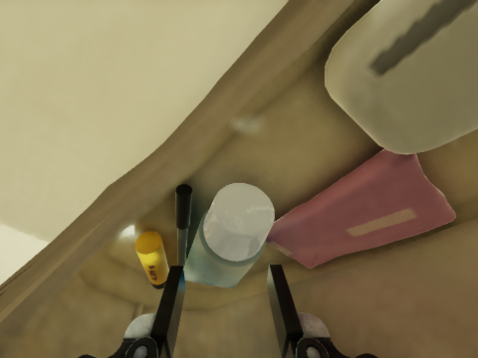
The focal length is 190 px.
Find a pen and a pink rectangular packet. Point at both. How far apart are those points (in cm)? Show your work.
Pen: at (185, 193), depth ≈ 9.0 cm
Pink rectangular packet: at (366, 195), depth ≈ 8.0 cm
Gap across the image ≈ 7.8 cm
Depth gap = 9.0 - 8.0 = 1.0 cm
Total distance = √(gap across the image² + depth gap²) = √(7.8² + 1.0²) = 7.9 cm
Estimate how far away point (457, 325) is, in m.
0.090
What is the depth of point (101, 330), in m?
0.147
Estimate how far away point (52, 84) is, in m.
0.069
